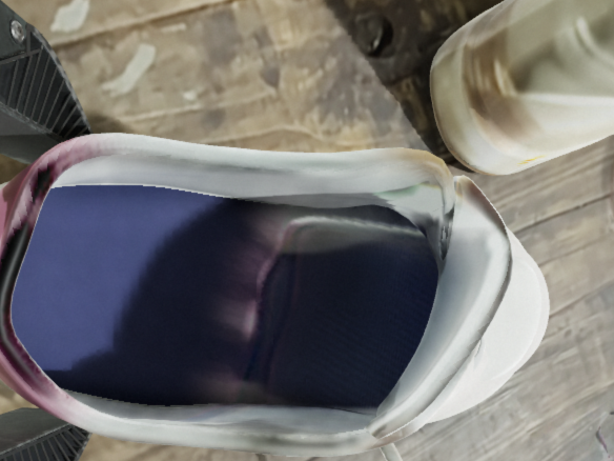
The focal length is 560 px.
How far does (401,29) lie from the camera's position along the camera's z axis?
0.999 ft

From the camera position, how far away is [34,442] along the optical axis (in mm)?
137

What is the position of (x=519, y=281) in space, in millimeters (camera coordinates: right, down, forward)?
(90, 23, 241)

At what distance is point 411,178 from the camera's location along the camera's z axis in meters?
0.177

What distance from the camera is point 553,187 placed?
335 millimetres

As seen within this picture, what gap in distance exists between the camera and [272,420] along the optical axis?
0.181m

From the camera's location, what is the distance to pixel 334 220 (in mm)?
237

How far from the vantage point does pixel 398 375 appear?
0.241m

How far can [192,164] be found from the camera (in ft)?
0.541

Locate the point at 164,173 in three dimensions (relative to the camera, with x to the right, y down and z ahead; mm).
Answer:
(-44, -16, 178)

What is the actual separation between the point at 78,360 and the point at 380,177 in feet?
0.392

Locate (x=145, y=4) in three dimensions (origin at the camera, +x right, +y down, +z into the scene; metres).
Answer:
(-0.068, -0.091, 0.256)

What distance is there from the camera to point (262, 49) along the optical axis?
0.274 m

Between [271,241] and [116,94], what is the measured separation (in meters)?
0.092

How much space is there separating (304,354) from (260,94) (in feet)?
0.402
